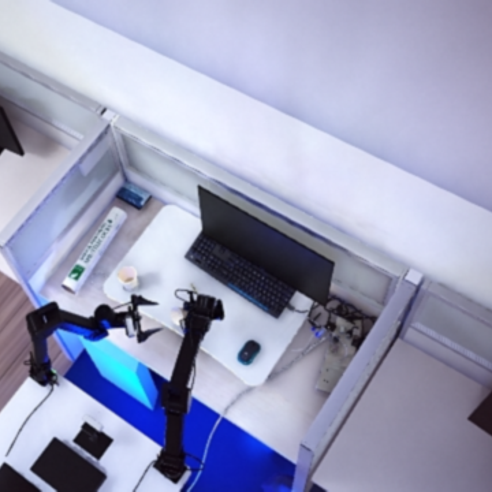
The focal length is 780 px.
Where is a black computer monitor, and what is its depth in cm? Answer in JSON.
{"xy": [220, 223], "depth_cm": 275.9}
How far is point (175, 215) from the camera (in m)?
3.068
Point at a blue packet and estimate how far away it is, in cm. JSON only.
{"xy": [133, 194], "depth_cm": 316.2}
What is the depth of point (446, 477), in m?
2.555
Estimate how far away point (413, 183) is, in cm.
209.2
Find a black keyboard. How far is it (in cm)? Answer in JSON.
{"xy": [243, 272], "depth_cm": 287.9}
